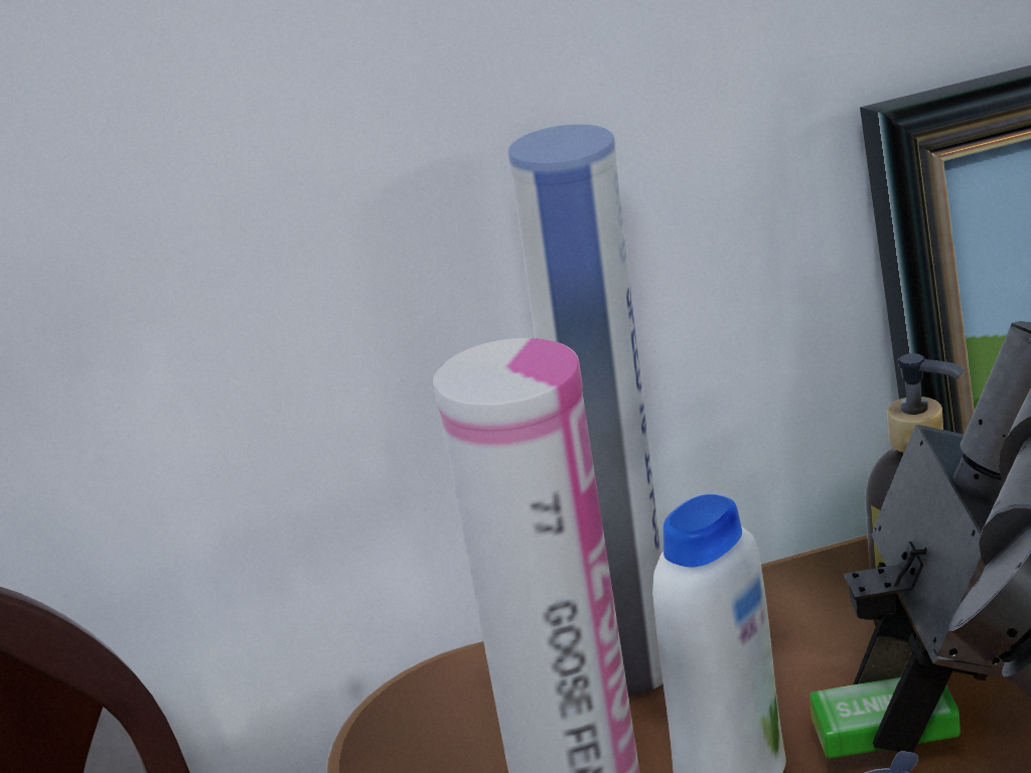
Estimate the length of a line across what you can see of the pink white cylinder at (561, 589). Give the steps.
Actual span ≈ 7.0 cm
Edges: (476, 603), (610, 582)
Span in pixels = √((610 − 476)² + (603 − 582)²) = 136 px
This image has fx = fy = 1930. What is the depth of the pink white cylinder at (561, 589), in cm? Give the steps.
Depth = focal length × actual span / span in pixels = 1930 × 7.0 / 136 = 99.3 cm
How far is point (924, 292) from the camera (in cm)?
133.3
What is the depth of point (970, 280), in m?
1.37
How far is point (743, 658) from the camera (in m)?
1.17
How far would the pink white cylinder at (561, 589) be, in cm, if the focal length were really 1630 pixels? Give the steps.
Depth = focal length × actual span / span in pixels = 1630 × 7.0 / 136 = 83.9 cm
